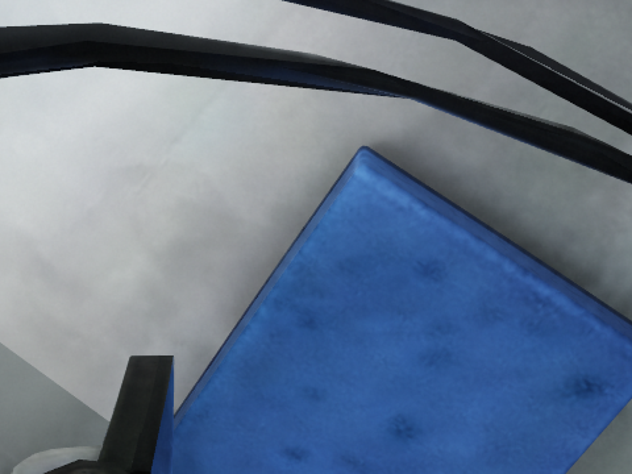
So how far is point (520, 67) from point (136, 303) (centimeters)?
12.1

How distant is point (21, 223) from point (211, 472) (centimeters)?
6.9

please estimate depth for point (146, 158)
Give it in centimeters.
19.9

Estimate depth: point (211, 472). Give it in centimeters.
19.8

How far off is point (21, 223) from whoever took this picture (centimeters)?
20.5

Point (136, 303) — depth (centimeters)?
20.9

